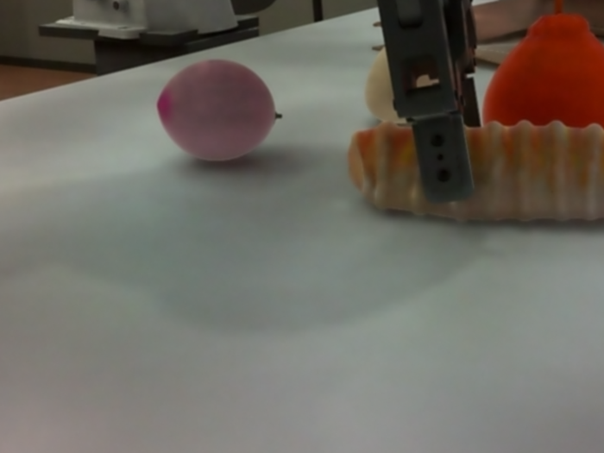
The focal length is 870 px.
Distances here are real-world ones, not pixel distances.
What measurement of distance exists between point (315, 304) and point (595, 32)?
25.46 inches

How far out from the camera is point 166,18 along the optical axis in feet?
3.208

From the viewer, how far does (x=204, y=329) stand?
317 mm

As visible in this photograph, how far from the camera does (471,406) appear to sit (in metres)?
0.263

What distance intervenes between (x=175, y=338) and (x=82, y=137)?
304 millimetres

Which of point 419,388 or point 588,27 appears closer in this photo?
point 419,388

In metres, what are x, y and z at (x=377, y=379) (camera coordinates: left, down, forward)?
(-0.024, 0.049, 0.280)

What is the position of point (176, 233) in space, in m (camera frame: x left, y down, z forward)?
(0.058, 0.003, 0.408)

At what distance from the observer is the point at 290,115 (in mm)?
624

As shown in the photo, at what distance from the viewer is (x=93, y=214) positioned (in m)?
0.437

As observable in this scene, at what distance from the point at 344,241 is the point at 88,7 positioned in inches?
29.65

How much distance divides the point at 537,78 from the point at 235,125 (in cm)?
16.8

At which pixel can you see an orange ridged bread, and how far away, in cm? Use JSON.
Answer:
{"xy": [553, 166], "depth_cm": 39.2}

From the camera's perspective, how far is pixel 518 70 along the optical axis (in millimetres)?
478

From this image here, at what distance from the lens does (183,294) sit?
13.58 inches

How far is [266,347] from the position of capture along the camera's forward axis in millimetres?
302

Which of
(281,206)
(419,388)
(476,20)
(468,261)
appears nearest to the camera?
(419,388)

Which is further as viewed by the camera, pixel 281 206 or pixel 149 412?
pixel 281 206

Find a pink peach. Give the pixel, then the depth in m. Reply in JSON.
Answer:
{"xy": [193, 98], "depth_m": 0.480}
